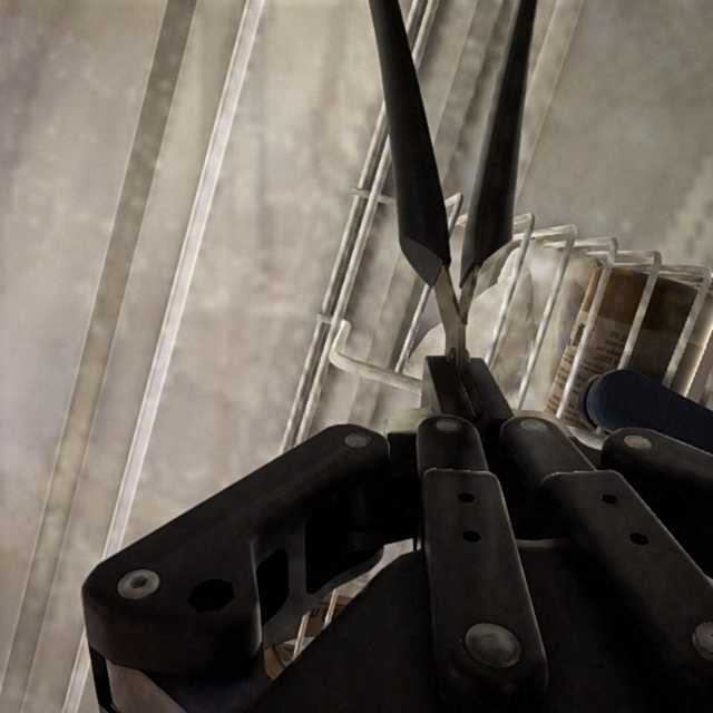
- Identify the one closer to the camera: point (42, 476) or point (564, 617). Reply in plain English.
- The nearer to the camera, of point (42, 476) and point (564, 617), is point (564, 617).
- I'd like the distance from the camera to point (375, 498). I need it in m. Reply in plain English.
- From the viewpoint of this photo, point (375, 498) is 0.115 meters away.
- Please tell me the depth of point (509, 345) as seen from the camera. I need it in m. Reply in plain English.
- The depth of point (509, 345) is 0.282 meters.
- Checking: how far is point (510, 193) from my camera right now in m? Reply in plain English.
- The camera is separated from point (510, 193) by 0.165 meters.
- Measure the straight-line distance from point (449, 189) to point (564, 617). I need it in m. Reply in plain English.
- The real-world distance between point (449, 189) and point (564, 617) is approximately 0.269 meters.
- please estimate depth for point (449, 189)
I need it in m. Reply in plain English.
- Along the camera's viewing axis, point (449, 189) is 0.321 meters out.
